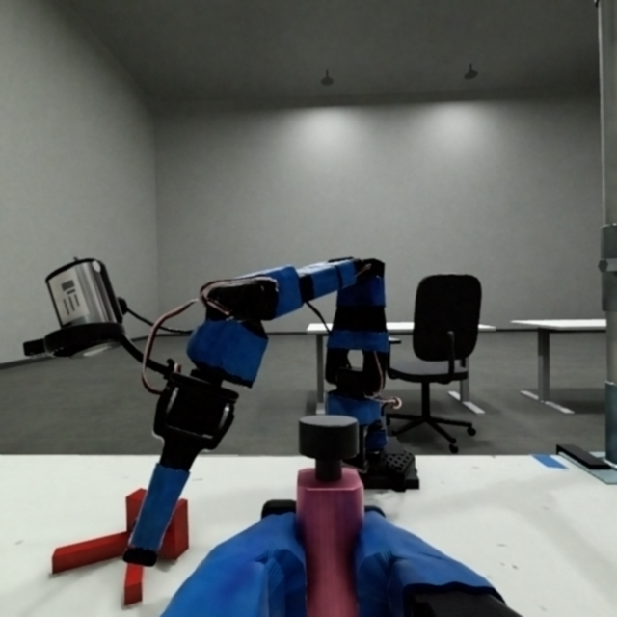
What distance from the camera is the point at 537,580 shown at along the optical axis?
0.26 m

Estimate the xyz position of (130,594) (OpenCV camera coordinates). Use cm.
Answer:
(-12.4, 19.9, 24.0)

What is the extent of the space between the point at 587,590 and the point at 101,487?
0.46 m

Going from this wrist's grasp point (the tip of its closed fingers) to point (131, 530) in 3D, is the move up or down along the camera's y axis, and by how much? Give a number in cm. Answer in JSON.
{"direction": "down", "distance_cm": 13.1}

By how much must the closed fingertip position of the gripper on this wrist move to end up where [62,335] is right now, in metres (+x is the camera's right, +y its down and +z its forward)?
(-0.147, -0.045, 0.118)

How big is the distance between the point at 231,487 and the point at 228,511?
4.6cm

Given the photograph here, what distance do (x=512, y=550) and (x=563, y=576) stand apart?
35 millimetres

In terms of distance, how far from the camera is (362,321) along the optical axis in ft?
1.21

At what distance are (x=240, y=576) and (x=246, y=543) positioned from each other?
0.01m

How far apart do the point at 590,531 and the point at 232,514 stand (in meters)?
0.33

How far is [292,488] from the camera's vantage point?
388 millimetres

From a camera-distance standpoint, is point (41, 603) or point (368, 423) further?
point (368, 423)

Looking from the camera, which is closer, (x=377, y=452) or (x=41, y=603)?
(x=41, y=603)

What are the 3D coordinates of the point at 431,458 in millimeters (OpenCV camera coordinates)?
(162, 198, 456)

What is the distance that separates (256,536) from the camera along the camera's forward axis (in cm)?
7.6

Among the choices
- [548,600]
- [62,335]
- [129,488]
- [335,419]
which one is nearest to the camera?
[335,419]

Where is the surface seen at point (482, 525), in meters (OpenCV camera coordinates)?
(0.160, 0.200, 0.318)

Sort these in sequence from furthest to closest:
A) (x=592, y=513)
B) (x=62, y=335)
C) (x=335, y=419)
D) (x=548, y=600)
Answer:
(x=592, y=513) → (x=548, y=600) → (x=62, y=335) → (x=335, y=419)

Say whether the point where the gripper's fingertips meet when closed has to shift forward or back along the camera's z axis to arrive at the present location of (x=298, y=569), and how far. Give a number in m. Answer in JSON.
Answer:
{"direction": "back", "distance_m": 0.021}

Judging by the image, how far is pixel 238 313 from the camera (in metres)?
0.25

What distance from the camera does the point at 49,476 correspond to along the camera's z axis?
1.394 feet

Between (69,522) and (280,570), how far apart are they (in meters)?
0.38

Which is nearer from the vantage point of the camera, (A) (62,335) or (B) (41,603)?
(A) (62,335)

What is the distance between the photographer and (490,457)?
45.6cm

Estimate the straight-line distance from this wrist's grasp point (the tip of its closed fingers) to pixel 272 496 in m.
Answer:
0.32

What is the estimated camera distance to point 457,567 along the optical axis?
6.2cm

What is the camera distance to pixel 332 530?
0.08m
